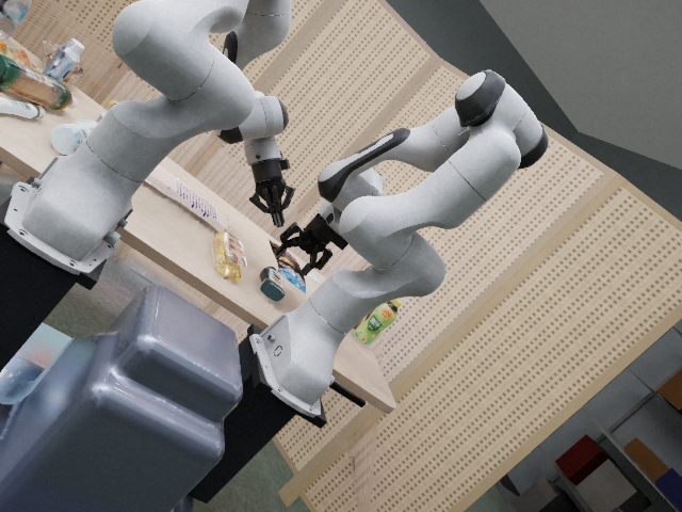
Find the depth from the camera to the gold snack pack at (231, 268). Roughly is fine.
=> 1.3 m
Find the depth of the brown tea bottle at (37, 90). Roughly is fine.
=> 1.2 m
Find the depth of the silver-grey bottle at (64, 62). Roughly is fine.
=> 1.4 m
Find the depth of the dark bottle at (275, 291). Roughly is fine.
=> 1.4 m
